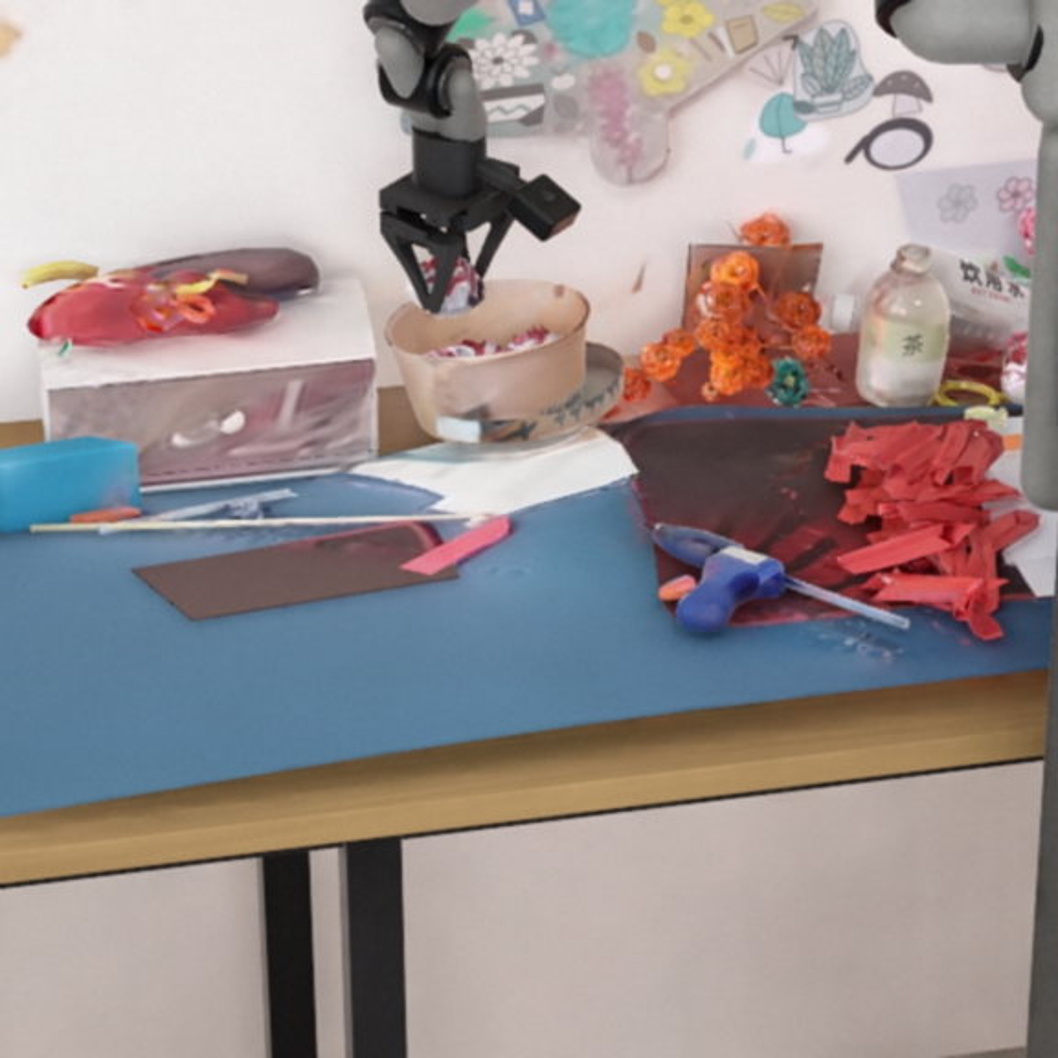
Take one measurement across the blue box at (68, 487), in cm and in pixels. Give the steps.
Physical size ≈ 5.9 cm
Endpoints: (61, 439), (73, 515)
Apparent size = sqrt((73 - 61)^2 + (515 - 439)^2) = 77 px
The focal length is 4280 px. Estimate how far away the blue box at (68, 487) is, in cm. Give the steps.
Distance from the camera = focal length * physical size / apparent size = 4280 * 5.9 / 77 = 327.9 cm
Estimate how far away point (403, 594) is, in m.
3.108
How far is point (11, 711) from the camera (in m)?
2.994
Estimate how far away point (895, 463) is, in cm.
315.0
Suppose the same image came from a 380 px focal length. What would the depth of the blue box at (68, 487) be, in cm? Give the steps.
Distance from the camera = focal length * physical size / apparent size = 380 * 5.9 / 77 = 29.1 cm
